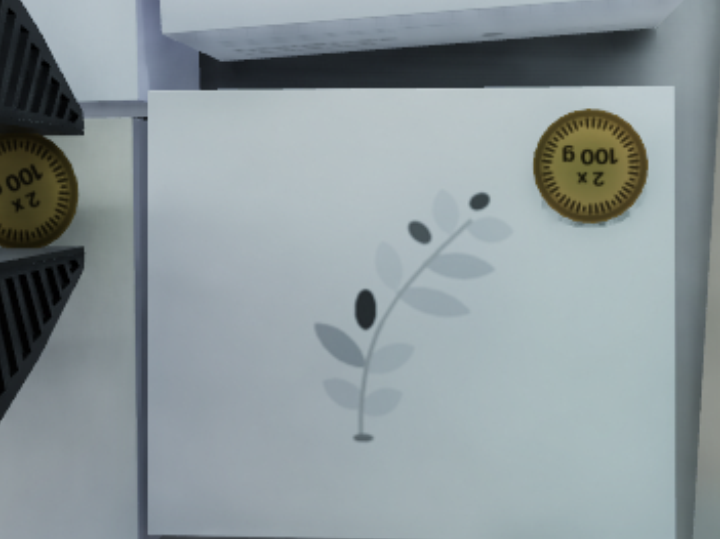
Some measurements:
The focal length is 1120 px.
The distance between the camera and the gold sticker at x=27, y=205 comes out to 203mm.
The distance between the lens and the spot at x=577, y=142 is 210mm.
The Euclidean distance from the gold sticker at x=27, y=205 to the spot at x=27, y=320 measures 27mm.
Going straight from the spot at x=126, y=5 to the spot at x=241, y=445 covers 89mm.
From the lens, the spot at x=604, y=164 is about 209mm away.
The z-distance from the camera to the spot at x=27, y=320 is 185mm.
The spot at x=241, y=445 is at a depth of 223mm.
